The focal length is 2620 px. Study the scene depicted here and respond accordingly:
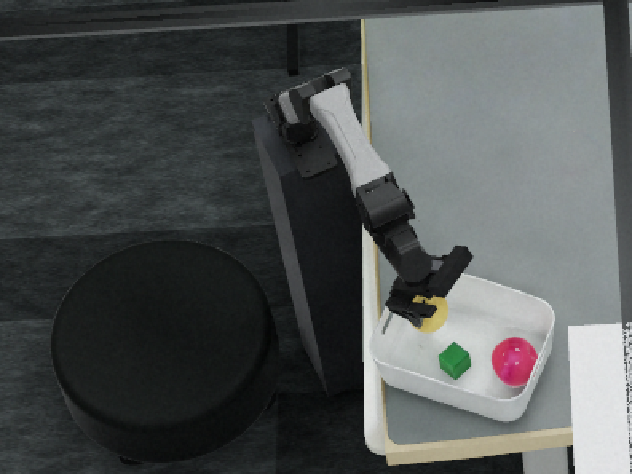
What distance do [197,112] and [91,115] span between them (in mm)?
236

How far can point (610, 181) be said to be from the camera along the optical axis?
15.100ft

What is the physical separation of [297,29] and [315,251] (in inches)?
41.62

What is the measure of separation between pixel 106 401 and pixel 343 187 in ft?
2.33

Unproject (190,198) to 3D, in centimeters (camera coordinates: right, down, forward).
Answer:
(-27.0, -8.2, 565.7)

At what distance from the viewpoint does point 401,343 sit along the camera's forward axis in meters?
4.46

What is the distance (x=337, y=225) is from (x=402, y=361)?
0.51m

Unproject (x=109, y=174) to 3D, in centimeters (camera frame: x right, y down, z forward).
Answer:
(-45.0, -13.5, 571.9)

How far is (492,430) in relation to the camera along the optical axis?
4350mm

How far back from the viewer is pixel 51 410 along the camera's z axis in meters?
5.40

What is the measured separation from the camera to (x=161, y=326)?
5.22 metres

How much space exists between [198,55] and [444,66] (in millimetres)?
1200

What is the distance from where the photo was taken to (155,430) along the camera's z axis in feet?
16.78

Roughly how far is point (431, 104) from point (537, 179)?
0.26 metres

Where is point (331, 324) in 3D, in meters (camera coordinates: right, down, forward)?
(0.030, 0.172, 5.132)

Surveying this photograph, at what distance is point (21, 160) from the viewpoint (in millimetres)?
5768

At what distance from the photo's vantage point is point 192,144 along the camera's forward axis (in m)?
5.74

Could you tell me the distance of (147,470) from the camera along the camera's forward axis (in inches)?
208.35
